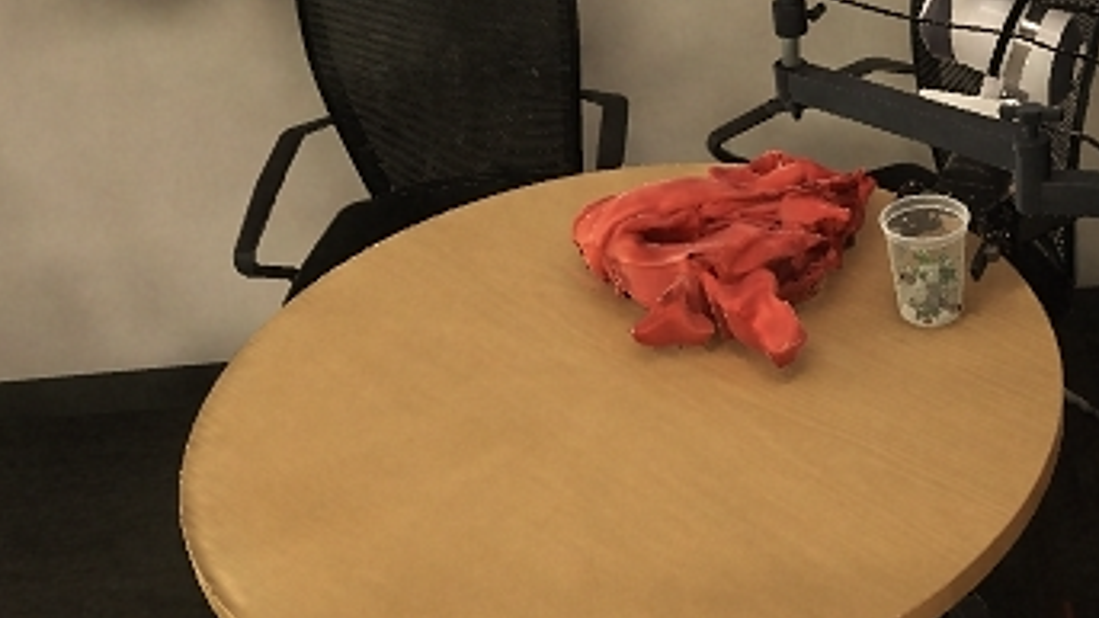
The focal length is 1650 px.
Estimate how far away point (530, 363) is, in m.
1.769
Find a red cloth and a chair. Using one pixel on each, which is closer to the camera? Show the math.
Red cloth: pixel (770, 225), depth ≈ 182.9 cm
Chair: pixel (434, 94), depth ≈ 264.5 cm
Comparison: 182.9 < 264.5
Closer: red cloth
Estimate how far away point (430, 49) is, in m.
2.613
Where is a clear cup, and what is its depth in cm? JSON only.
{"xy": [911, 222], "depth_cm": 176.2}
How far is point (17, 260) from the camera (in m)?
2.983
